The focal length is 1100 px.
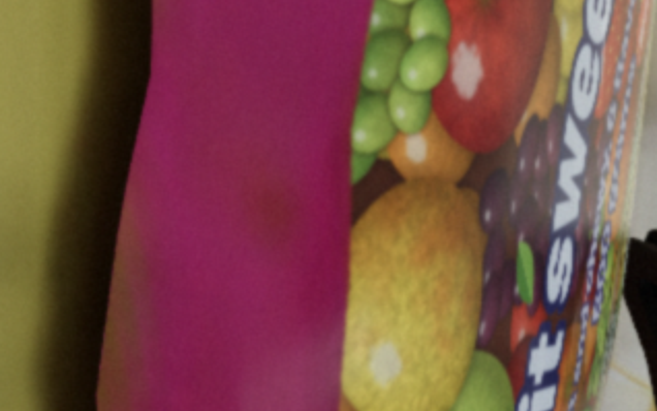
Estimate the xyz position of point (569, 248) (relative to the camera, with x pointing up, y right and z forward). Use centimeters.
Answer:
(-0.9, 4.8, 21.8)

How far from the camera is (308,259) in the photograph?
0.143 meters

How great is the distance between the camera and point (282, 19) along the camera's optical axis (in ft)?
0.451

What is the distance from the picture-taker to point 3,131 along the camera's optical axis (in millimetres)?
128

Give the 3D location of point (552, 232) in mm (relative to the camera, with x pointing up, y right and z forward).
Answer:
(-5, 42, 204)

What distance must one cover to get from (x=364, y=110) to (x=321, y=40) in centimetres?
1.2

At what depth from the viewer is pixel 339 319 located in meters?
0.147

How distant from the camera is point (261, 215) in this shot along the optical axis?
13.9cm

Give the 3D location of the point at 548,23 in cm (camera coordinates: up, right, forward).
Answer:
(3.1, 3.7, 18.2)

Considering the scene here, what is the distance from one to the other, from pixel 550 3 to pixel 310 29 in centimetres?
5.9

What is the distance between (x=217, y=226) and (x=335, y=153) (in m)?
0.019

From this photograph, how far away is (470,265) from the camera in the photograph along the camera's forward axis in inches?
6.59

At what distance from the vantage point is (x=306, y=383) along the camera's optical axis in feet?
0.474

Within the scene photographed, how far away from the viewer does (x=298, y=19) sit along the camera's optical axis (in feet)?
0.454

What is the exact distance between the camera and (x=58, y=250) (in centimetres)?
14.0

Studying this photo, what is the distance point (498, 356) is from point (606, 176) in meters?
0.074
